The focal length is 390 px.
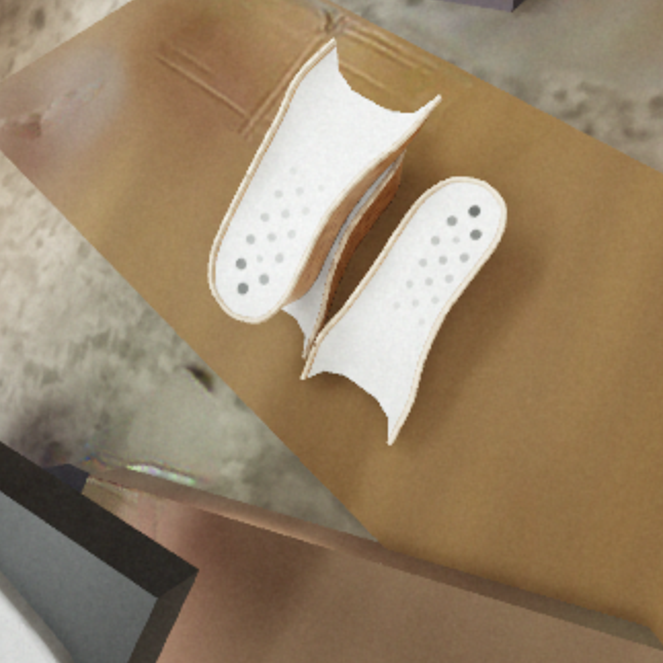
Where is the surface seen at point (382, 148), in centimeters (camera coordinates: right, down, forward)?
(4.0, -10.8, 22.5)

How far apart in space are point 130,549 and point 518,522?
9.14 inches

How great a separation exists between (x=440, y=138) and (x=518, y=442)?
235mm

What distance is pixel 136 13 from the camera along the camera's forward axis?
0.418m

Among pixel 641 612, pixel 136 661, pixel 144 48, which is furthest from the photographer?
pixel 144 48

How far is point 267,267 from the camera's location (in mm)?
247

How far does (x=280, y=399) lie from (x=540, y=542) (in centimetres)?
20.5

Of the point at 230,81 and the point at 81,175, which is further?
the point at 81,175

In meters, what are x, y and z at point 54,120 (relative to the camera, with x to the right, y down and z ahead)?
(-0.241, -0.201, 0.431)

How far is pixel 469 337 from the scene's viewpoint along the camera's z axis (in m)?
0.260

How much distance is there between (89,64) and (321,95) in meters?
0.305

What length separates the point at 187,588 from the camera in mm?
93

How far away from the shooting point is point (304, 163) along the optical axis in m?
0.240

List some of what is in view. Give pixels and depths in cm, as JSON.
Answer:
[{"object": "sole", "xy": [432, 232], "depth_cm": 23.9}]

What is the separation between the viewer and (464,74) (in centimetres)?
29.0

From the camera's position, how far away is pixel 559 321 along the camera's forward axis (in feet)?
0.785

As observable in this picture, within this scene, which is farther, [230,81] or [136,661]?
[230,81]

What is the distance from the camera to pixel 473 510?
243mm
